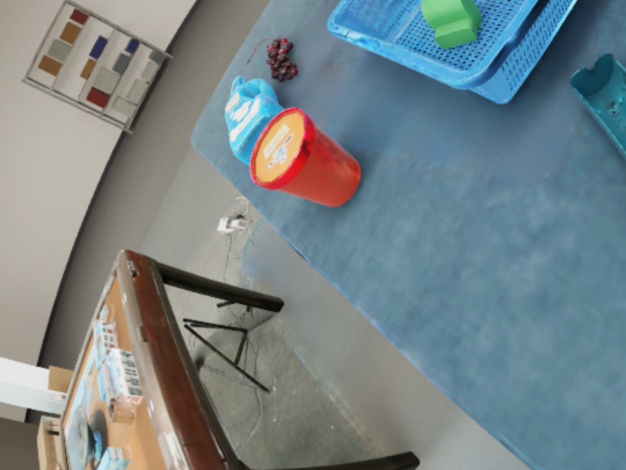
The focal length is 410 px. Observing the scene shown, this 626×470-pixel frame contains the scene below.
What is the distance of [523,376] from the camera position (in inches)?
13.28

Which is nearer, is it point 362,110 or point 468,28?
point 468,28

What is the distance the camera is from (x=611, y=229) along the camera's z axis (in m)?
0.31

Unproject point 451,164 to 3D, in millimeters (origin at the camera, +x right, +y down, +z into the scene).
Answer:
(168, -85, 474)

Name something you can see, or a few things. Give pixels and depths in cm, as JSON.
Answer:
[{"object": "green compartment box", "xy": [453, 24], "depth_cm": 48.7}, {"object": "blue basket", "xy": [342, 22], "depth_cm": 59.0}, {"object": "red canister", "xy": [330, 166], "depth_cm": 53.5}]

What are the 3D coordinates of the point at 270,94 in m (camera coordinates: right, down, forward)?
(-0.085, -0.277, 0.782)

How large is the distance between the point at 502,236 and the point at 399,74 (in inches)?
12.61

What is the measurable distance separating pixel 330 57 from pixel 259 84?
0.17 metres

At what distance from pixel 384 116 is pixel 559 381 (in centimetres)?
43.1

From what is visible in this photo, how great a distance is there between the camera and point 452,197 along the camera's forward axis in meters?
0.46

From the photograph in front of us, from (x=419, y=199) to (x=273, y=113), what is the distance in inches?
13.96

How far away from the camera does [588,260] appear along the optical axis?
32.3 cm

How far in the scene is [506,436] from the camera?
328 millimetres

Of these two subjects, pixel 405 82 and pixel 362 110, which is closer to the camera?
pixel 405 82

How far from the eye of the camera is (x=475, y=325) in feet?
1.28

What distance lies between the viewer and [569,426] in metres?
0.29

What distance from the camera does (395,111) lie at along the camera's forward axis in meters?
0.57
